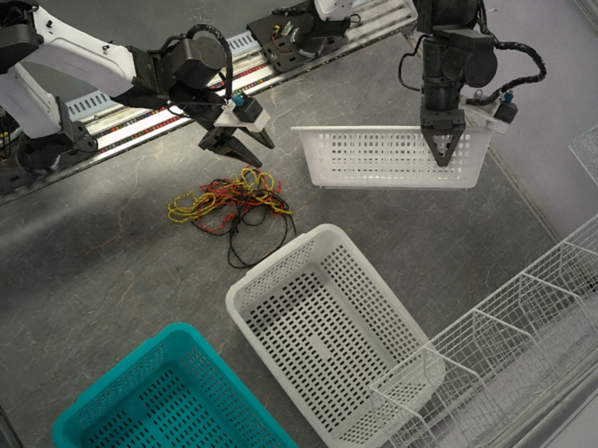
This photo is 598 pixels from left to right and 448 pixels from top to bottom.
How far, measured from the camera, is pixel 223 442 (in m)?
1.171

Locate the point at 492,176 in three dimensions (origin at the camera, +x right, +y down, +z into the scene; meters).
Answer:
(0.428, -0.104, 1.566)

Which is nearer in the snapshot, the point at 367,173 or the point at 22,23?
the point at 22,23

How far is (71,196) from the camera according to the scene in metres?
1.248

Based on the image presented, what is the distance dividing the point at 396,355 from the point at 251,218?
37.2 cm

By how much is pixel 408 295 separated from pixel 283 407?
13.41 inches

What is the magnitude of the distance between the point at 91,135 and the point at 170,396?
499 mm

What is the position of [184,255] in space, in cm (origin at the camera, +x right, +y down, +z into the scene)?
(-20.6, 5.7, 127.4)

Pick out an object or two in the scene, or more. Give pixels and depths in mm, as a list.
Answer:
- white plastic basket [475,140]: 1151 mm
- white wire rack [470,311]: 1059 mm
- black cable [239,218]: 1297 mm
- teal plastic basket [69,431]: 1043 mm

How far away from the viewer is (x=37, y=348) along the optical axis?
1139 millimetres

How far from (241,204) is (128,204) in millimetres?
206

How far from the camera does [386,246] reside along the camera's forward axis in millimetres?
1414

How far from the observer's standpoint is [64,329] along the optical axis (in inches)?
45.78

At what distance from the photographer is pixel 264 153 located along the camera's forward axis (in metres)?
1.403

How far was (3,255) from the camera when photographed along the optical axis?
1175mm

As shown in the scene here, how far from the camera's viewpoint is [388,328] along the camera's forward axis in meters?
1.286

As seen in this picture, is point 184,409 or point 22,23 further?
point 184,409

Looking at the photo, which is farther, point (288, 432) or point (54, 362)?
point (288, 432)
